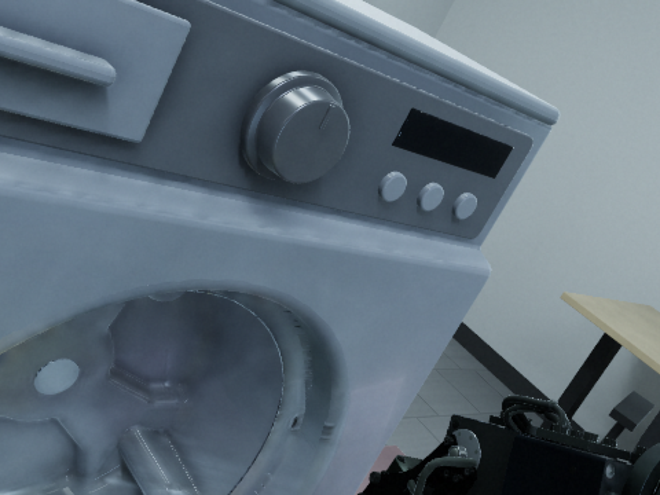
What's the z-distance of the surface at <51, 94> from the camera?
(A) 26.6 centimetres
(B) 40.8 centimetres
A
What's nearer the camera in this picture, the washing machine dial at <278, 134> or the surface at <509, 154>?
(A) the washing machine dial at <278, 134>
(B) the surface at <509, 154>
A
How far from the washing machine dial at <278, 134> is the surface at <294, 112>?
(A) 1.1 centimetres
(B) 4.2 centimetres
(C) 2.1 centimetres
A
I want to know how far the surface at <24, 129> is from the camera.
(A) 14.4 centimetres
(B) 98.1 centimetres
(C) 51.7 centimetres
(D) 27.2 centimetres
D
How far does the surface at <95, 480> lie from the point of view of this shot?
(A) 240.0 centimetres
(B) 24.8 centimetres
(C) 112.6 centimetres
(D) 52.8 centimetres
D
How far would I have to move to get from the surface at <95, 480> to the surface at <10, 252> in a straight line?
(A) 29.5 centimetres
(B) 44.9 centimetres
A
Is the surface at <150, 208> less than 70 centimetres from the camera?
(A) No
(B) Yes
B
